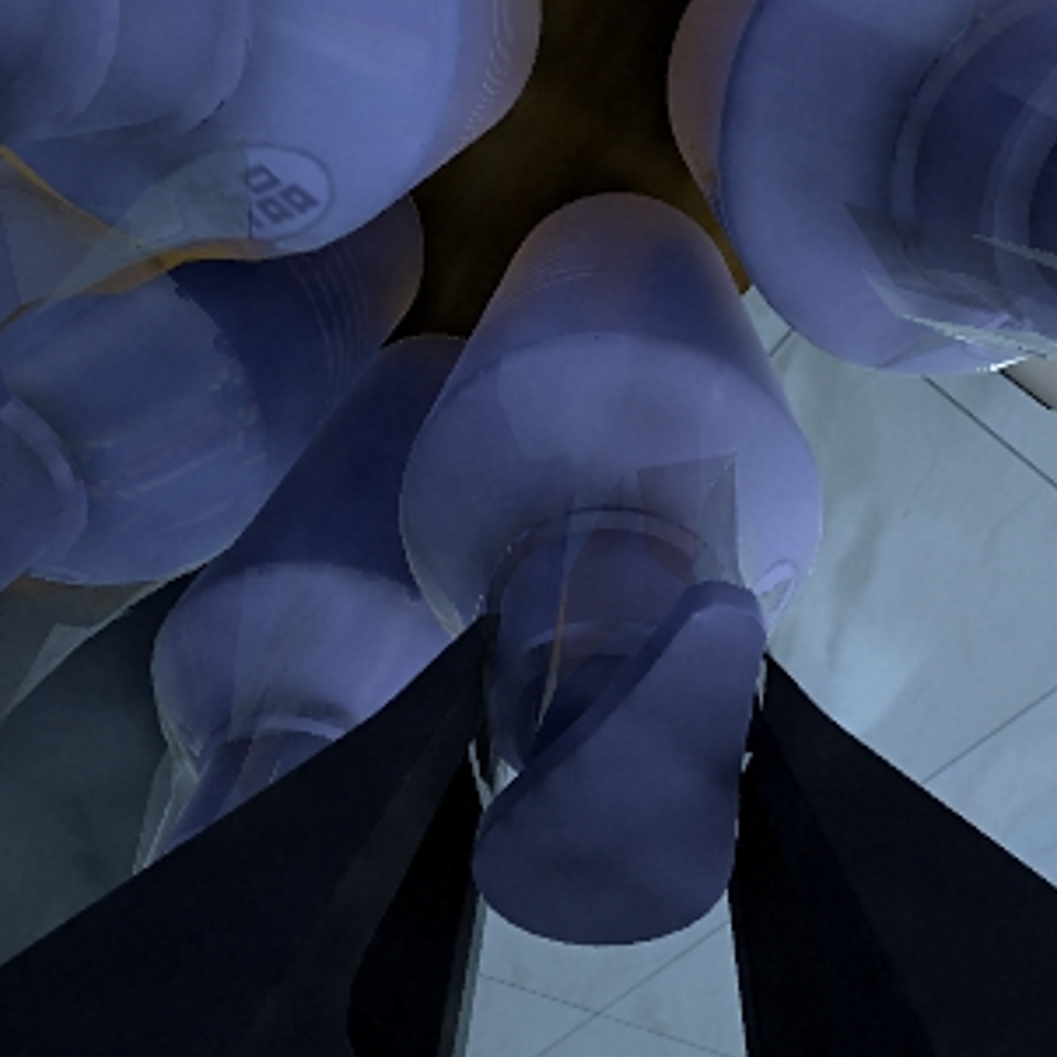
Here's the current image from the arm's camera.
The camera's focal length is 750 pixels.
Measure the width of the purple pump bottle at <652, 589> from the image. 0.072 meters
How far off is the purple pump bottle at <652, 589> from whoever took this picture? 0.082 meters
